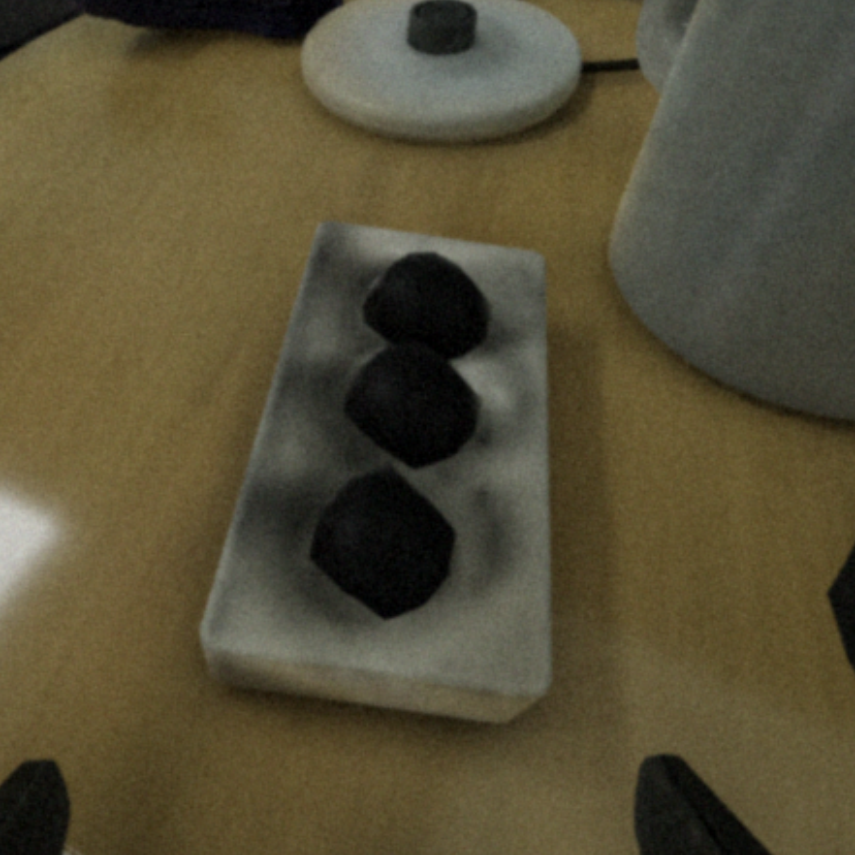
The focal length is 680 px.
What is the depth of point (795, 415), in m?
0.226
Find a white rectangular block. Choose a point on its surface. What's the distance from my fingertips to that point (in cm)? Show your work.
Where the fingertips would meet: at (350, 777), depth ≈ 10.8 cm
White rectangular block: at (326, 557), depth ≈ 16.1 cm
Ahead = object depth − fingertip depth = 16.1 − 10.8 = 5.3 cm
Right of the fingertips ≈ -0.6 cm
Down from the fingertips ≈ -2.7 cm
Straight-line distance = √(ahead² + right² + down²) = √(5.3² + (-0.6)² + (-2.7)²) = 6.0 cm
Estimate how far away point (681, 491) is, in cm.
21.0
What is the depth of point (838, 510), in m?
0.205
